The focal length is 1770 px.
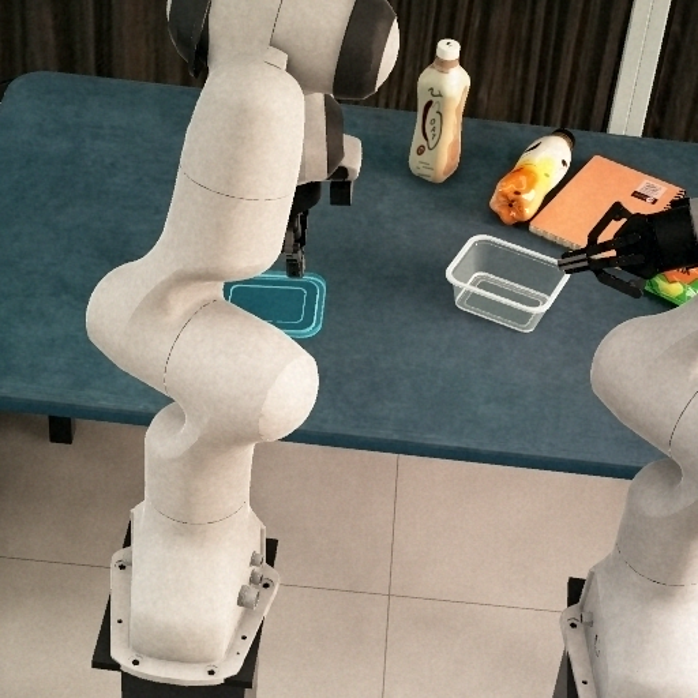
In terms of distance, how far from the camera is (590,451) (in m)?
2.16

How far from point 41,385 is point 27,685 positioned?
2.390 feet

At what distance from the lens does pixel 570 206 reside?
2.51 meters

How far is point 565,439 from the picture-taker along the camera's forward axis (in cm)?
217.4

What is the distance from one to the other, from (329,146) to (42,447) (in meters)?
1.27

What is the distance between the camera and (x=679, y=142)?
2.67m

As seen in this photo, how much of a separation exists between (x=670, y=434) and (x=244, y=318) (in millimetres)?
423

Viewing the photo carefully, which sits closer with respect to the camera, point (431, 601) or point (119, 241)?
point (119, 241)

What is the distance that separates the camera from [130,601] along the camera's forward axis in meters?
1.92

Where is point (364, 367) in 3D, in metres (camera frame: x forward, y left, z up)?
(2.246, -0.020, -0.023)

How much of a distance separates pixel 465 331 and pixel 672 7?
0.63 m

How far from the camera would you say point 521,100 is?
270.9 cm

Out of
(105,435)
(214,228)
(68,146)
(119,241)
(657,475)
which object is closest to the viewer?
(214,228)

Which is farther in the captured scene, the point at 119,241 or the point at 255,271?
the point at 119,241

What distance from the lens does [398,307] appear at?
233.8 cm

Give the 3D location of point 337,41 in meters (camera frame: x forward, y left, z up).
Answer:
(1.615, 0.011, 0.280)

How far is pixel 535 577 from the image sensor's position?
116.55 inches
